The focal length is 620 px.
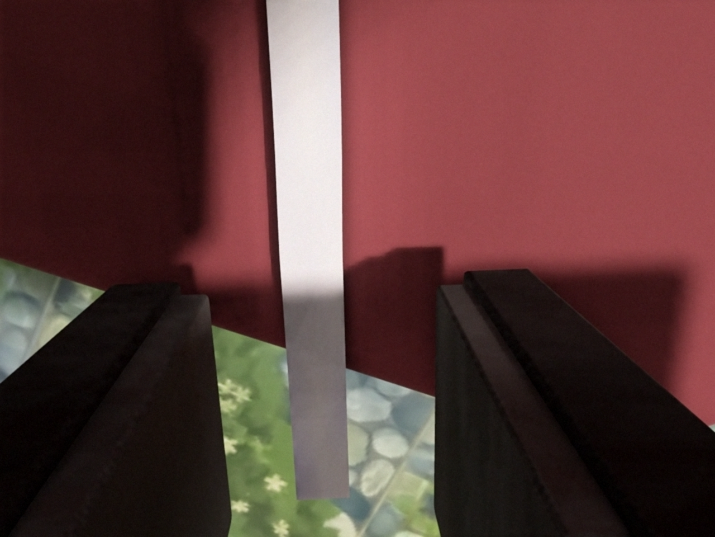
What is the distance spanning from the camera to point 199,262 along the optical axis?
0.264 ft

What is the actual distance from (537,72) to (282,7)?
0.031 meters

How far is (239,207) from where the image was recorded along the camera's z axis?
0.257ft

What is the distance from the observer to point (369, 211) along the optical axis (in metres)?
0.079

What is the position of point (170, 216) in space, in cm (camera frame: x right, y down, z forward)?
(-2.4, -0.7, 7.8)

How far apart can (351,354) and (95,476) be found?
2.13 inches

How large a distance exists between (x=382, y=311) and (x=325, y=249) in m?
0.015

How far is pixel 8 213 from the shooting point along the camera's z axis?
77 millimetres

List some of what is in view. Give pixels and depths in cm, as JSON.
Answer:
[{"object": "long white strip", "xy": [316, 198], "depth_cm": 7.1}]

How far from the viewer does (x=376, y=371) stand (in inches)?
3.42

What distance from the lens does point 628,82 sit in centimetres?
7.6

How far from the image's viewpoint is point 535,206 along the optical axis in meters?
0.080

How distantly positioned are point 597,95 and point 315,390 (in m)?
0.051

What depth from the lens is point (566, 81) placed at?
0.247ft

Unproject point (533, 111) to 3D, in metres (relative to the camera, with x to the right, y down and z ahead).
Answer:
(0.022, -0.019, 0.076)

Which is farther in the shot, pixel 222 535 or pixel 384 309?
pixel 384 309
